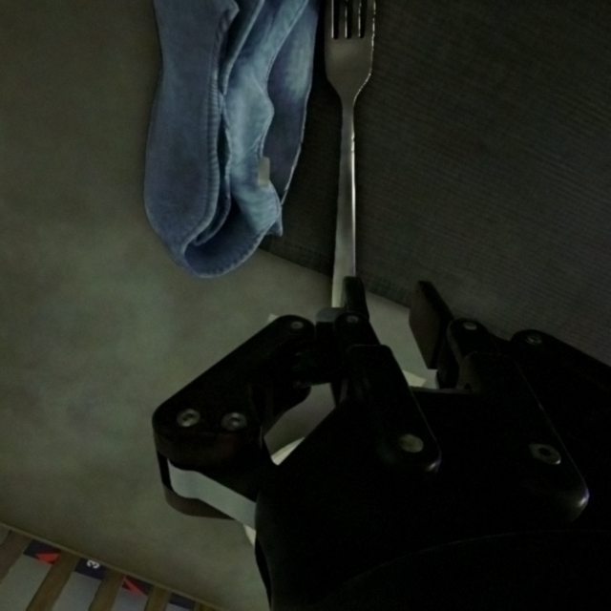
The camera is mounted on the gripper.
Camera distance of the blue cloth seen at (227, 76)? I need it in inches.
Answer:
5.9
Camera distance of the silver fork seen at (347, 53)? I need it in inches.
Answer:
7.7
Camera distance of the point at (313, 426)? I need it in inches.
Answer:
12.1
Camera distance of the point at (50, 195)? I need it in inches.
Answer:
9.3
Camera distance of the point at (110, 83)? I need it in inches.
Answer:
8.2
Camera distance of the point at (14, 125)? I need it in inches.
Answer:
8.6
